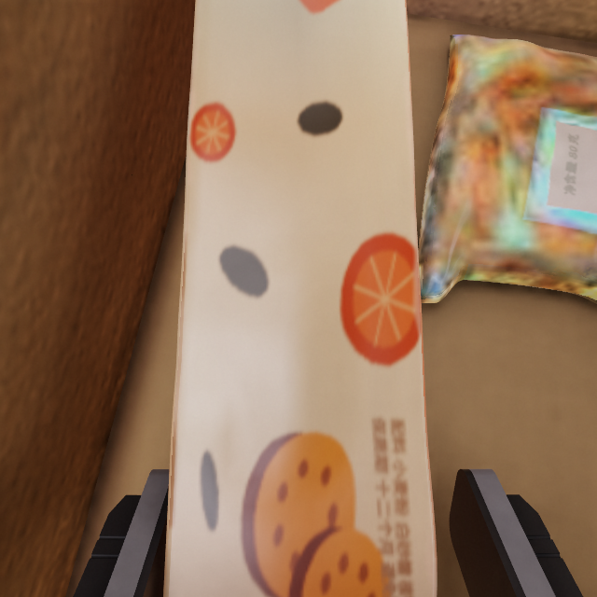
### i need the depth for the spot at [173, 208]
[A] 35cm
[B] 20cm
B

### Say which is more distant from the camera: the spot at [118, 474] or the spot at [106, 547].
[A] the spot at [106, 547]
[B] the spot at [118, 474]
B

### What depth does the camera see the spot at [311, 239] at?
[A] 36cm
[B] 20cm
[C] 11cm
C

